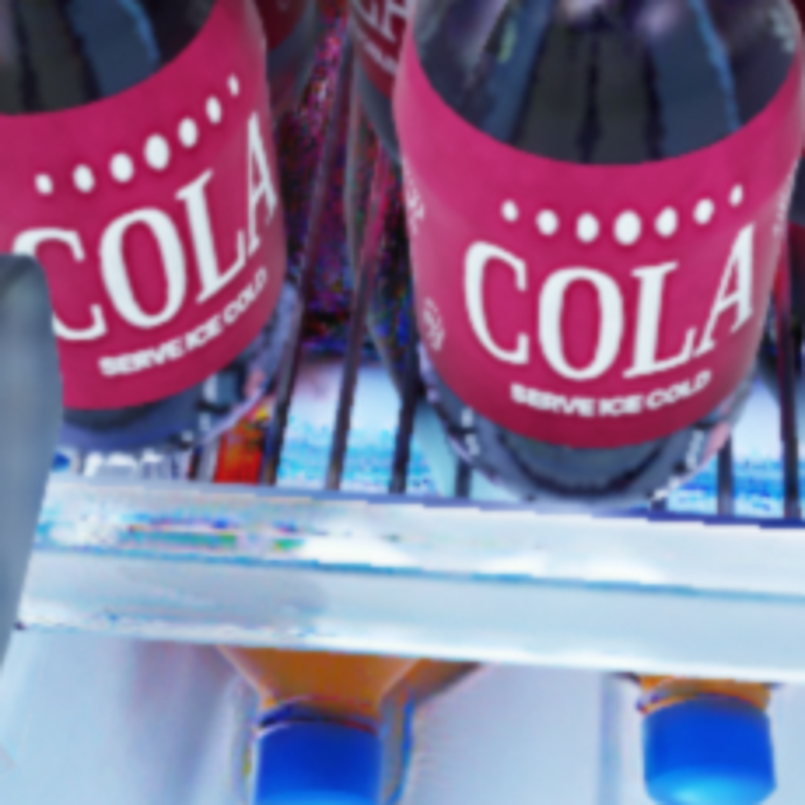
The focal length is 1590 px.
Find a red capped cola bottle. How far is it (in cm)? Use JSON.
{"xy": [614, 341], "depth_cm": 19.6}
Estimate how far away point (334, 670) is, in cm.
38.5
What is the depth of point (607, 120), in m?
0.17
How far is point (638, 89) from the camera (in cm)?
17.1
